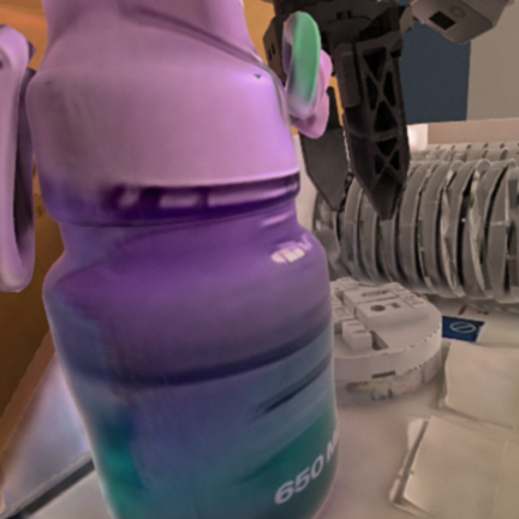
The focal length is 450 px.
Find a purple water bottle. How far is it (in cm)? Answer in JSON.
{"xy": [245, 322], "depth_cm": 11.5}
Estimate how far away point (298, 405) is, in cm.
13.5
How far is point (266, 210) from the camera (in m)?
0.122
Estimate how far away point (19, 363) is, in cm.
25.8
